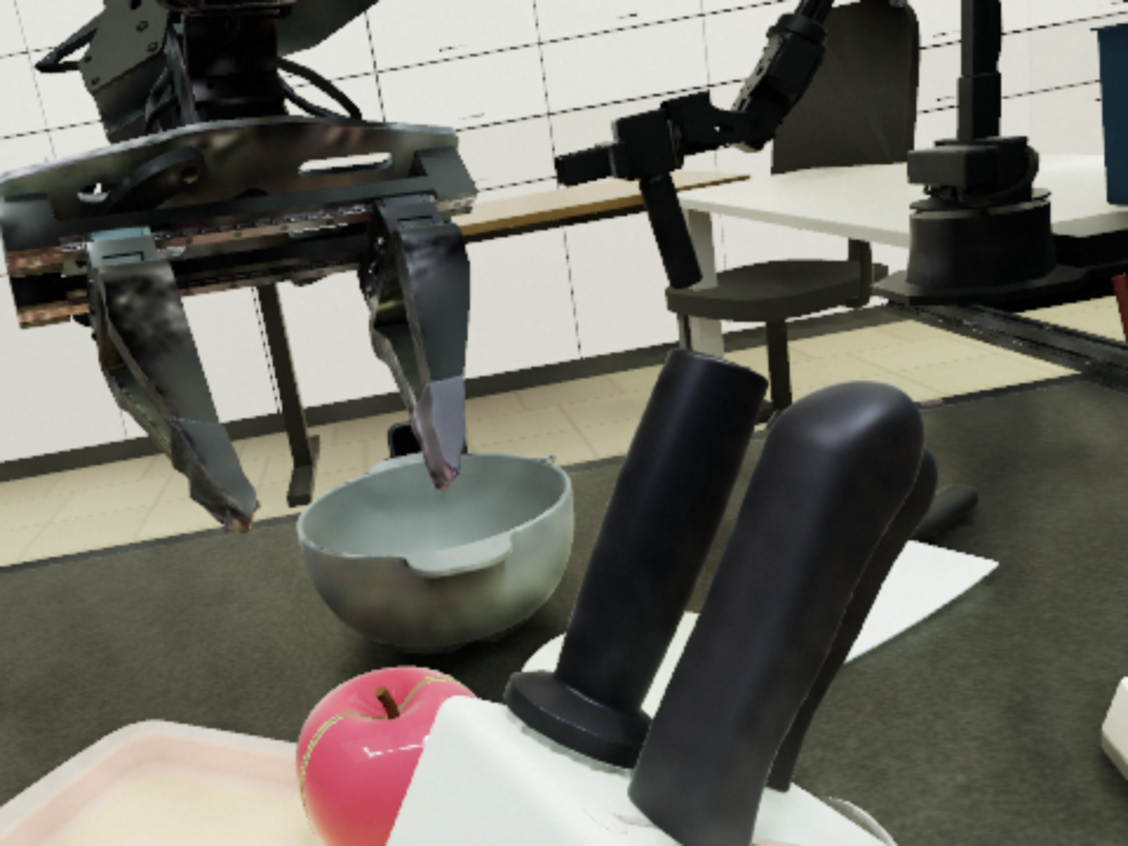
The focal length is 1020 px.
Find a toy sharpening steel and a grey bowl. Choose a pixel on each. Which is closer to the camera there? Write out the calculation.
Toy sharpening steel: at (593, 708), depth ≈ 13.6 cm
Grey bowl: at (407, 532), depth ≈ 52.3 cm
Compare the depths: 13.6 < 52.3
Closer: toy sharpening steel
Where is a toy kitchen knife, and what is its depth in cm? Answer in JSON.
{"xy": [816, 506], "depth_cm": 11.3}
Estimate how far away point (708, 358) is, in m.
0.14
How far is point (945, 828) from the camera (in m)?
0.29
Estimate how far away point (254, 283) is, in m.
0.34
